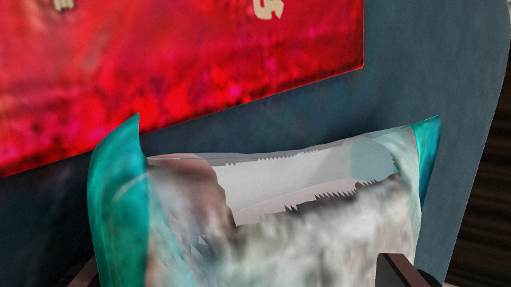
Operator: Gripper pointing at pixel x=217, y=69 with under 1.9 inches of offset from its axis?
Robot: Nope
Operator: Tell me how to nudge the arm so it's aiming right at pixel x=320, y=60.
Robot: 1 inch to the right; 3 inches up
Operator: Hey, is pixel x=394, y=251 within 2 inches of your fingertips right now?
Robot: Nope
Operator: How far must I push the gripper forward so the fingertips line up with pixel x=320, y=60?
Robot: Approx. 3 inches
